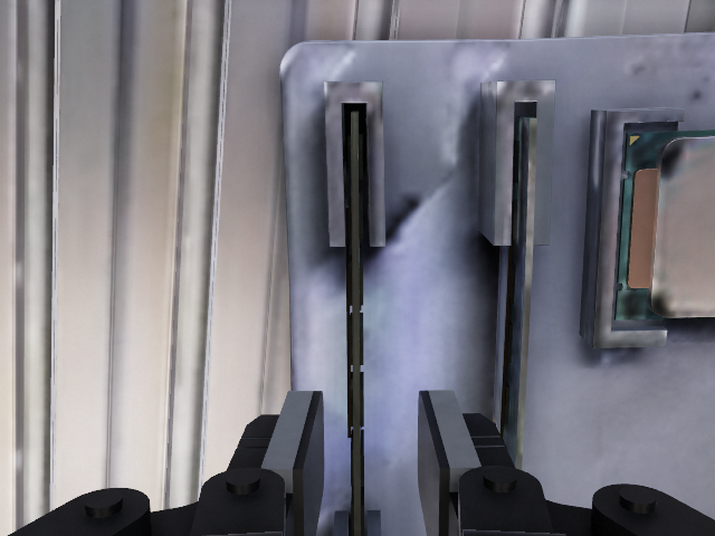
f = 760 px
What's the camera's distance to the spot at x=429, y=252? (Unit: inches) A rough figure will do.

7 in.

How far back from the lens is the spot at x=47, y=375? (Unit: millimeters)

The spot at x=47, y=375 sits about 207 mm away.

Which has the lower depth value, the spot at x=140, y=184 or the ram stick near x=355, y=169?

I'd say the ram stick near x=355, y=169.

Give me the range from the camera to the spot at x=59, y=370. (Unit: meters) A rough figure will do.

It's about 0.20 m away.

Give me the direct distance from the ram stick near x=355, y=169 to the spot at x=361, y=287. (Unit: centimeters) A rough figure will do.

Around 3 cm.

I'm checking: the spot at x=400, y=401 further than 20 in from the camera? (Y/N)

N.

